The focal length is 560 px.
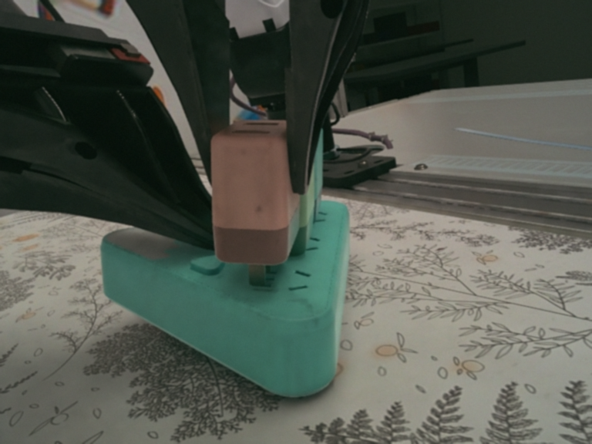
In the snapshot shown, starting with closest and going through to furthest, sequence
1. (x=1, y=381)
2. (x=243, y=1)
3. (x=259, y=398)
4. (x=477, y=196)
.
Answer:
(x=259, y=398) < (x=1, y=381) < (x=477, y=196) < (x=243, y=1)

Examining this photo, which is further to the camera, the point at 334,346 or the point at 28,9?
the point at 28,9

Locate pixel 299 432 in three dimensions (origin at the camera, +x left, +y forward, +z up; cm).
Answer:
(-0.1, 18.3, -6.9)

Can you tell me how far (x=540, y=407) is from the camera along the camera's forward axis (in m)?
0.17

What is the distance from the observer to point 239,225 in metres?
0.19

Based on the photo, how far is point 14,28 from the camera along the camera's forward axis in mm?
198

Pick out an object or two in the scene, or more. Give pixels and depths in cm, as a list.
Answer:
- pink plug [257,236]: 19.5 cm

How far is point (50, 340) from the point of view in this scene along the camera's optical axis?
291 mm

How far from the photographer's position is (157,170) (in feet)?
0.78

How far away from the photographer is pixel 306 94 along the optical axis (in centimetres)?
17.9

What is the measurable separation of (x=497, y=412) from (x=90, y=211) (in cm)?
16.8

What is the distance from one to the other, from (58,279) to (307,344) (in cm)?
25.7

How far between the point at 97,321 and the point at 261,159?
16.8 cm

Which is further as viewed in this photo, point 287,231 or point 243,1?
point 243,1

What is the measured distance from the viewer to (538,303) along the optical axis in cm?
23.4

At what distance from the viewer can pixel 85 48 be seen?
0.757 feet

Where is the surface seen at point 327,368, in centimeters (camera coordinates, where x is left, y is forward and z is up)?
(-1.1, 19.9, -5.2)

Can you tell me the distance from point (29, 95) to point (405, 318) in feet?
0.57
